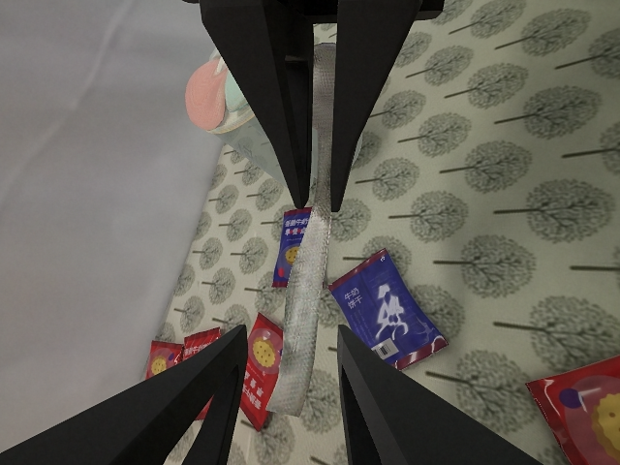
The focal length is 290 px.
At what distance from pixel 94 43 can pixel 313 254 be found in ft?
1.592

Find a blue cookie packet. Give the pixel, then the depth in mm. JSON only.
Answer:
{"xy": [366, 303], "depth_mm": 256}

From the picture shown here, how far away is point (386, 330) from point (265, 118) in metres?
0.200

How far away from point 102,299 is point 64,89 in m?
0.275

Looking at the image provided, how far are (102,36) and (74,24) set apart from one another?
31 millimetres

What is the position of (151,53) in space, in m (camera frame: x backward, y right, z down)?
(-0.449, -0.246, -0.277)

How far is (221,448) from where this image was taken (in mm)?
83

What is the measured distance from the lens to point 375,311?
24.9cm

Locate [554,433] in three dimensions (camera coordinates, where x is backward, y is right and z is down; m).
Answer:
(-0.171, 0.144, 0.119)

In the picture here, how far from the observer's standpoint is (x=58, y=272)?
14.08 inches

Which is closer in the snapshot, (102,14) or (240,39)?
(240,39)

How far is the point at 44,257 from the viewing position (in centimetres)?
34.8

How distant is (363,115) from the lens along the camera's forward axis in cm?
9.2

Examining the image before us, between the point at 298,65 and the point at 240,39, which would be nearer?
the point at 240,39

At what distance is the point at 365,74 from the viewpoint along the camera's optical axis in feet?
0.270

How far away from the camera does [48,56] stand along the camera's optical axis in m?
0.361

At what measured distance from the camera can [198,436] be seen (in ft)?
0.279

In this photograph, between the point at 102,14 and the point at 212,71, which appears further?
the point at 102,14
